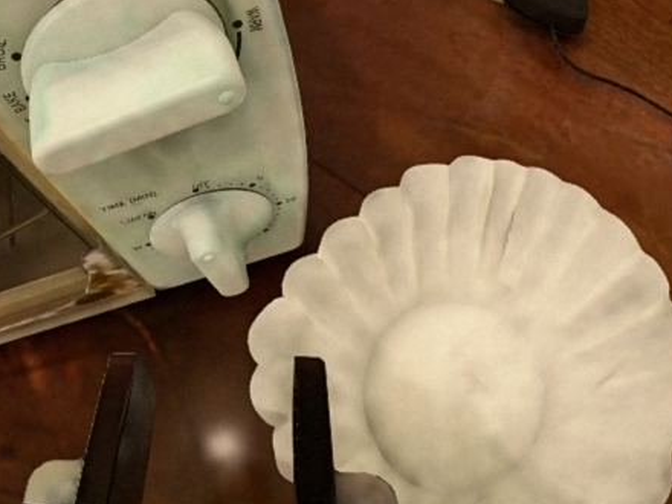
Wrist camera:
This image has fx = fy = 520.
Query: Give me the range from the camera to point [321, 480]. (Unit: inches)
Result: About 3.5 inches
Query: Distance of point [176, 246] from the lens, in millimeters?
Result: About 154 millimeters
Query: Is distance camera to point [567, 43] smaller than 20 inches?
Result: Yes
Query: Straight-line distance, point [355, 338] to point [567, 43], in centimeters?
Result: About 21.2 centimeters
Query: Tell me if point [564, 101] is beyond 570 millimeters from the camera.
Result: No
